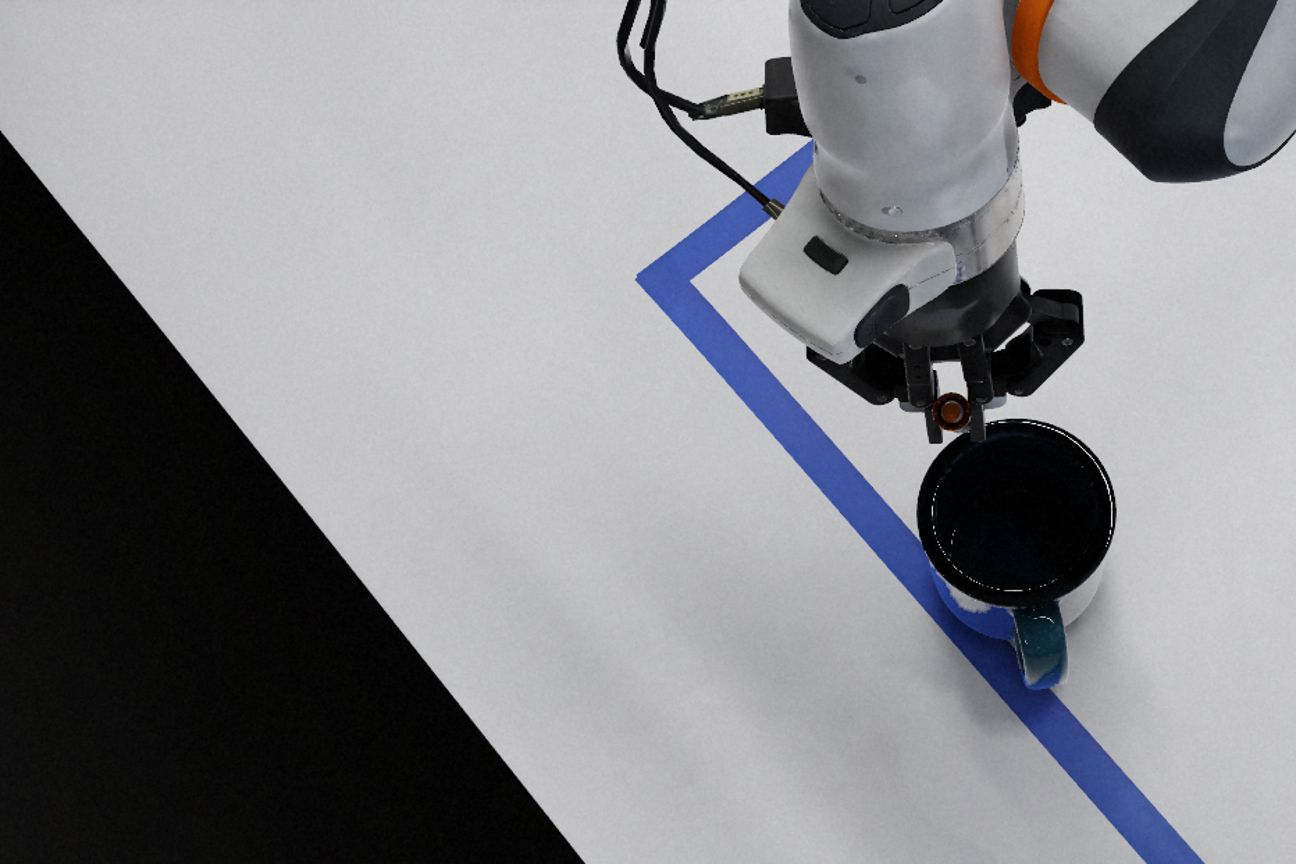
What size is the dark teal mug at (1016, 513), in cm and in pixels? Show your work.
Physical span ≈ 12.5 cm
Opposite edges: (977, 631), (1047, 423)
Span in the image = √((1047 - 977)² + (631 - 423)²) = 219 px
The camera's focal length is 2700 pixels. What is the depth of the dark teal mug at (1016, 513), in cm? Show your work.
Depth = focal length × physical span / span in the image = 2700 × 12.5 / 219 = 154.1 cm
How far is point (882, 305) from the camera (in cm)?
116.5
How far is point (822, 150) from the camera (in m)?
1.15
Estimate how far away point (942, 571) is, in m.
1.43
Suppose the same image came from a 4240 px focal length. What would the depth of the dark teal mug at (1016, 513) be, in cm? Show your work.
Depth = focal length × physical span / span in the image = 4240 × 12.5 / 219 = 242.0 cm
